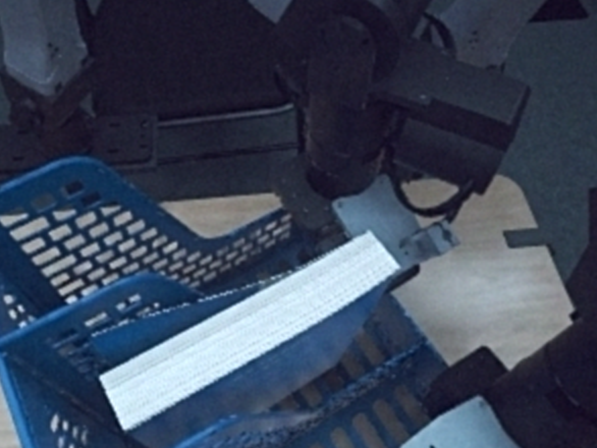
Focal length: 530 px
Which has the lower depth value, the book at column 174, row 353 or pixel column 25, row 420? -> pixel column 25, row 420
From this vantage point, how far off is pixel column 447, row 110? I need it in cm. -> 30.6
85 centimetres: is pixel column 386, row 214 farther than that from the camera? Yes or no? -> No
Does the gap between the lens and pixel column 567, row 64 exceed 230 centimetres? Yes or no? -> No
Is pixel column 457, row 13 or is pixel column 1, row 104 the farther one from the camera? -> pixel column 1, row 104
